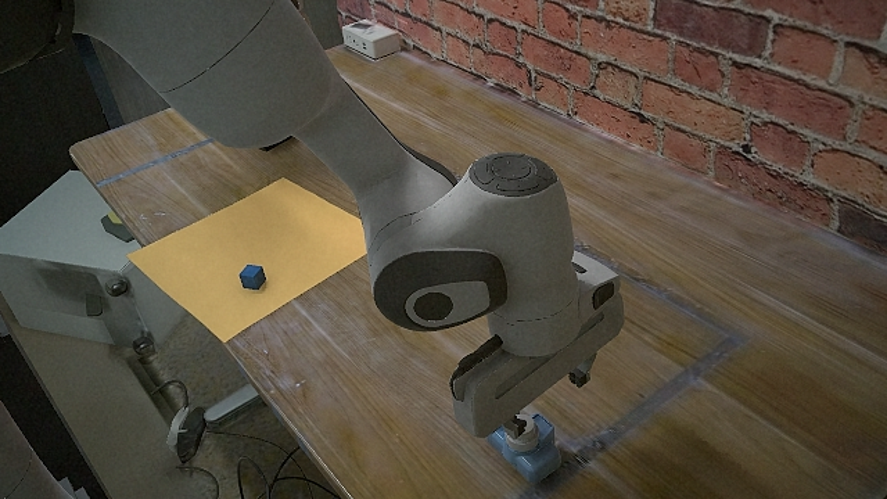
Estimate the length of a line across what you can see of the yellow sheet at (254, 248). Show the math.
Physical span ≈ 29.9 cm
Edge pixels: (174, 299), (329, 202)
Apparent span = √((329 − 174)² + (299 − 202)²) = 183 px
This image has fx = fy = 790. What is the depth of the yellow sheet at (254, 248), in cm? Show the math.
Depth = focal length × physical span ÷ apparent span = 790 × 29.9 ÷ 183 = 129.1 cm
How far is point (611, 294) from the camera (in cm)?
74.9
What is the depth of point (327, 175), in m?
1.402
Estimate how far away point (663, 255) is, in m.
1.110
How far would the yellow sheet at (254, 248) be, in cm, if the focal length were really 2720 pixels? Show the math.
Depth = focal length × physical span ÷ apparent span = 2720 × 29.9 ÷ 183 = 444.4 cm
